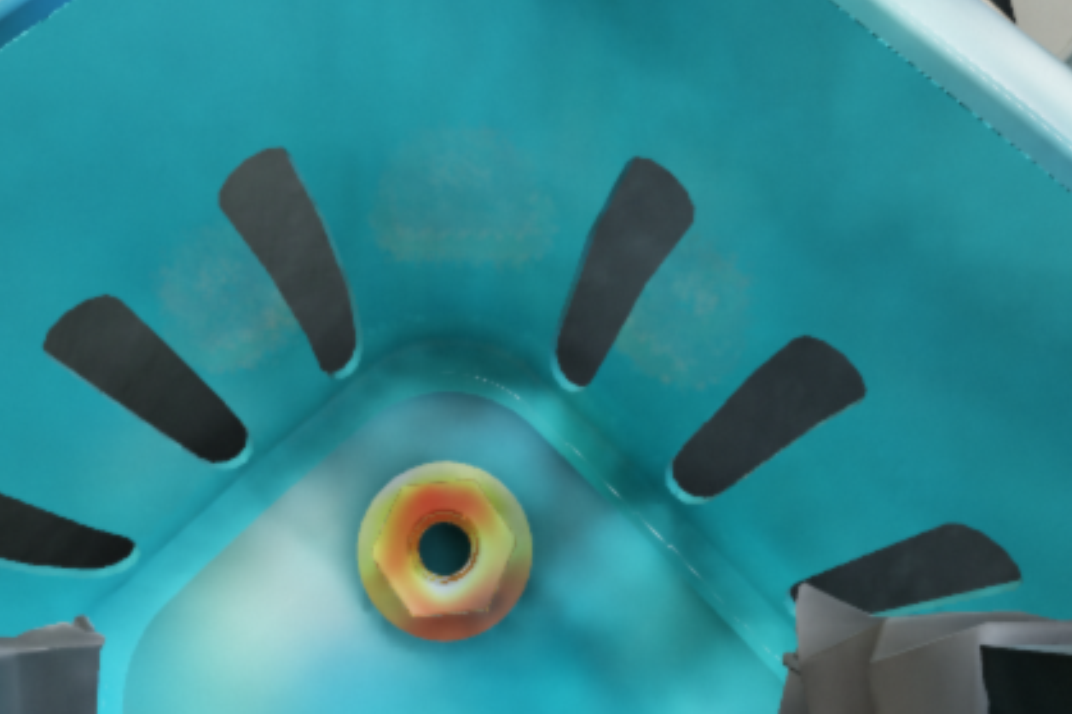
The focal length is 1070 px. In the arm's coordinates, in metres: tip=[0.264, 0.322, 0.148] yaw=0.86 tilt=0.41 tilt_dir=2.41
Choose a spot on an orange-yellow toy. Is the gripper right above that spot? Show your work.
Orange-yellow toy: at (400, 525)
Going straight down, the gripper lands at: (455, 620)
Gap right in the picture ≈ -0.009 m
Gap up in the picture ≈ 0.017 m
Picture right, in the arm's axes = (cos(yaw), sin(yaw)) = (cos(0.86), sin(0.86)) = (0.652, 0.758)
Picture up, in the arm's axes = (-sin(yaw), cos(yaw)) = (-0.758, 0.652)
Move = gap right × picture right + gap up × picture up = -0.009 × (0.652, 0.758) + 0.017 × (-0.758, 0.652) = (-0.019, 0.004) m
Goal = tip + move = (0.264, 0.322) + (-0.019, 0.004) = (0.245, 0.326) m
Distance to move = √((-0.019)² + 0.004²) = 0.019 m
Lined up (within 0.02 m)? 0.019 < 0.02, so yes
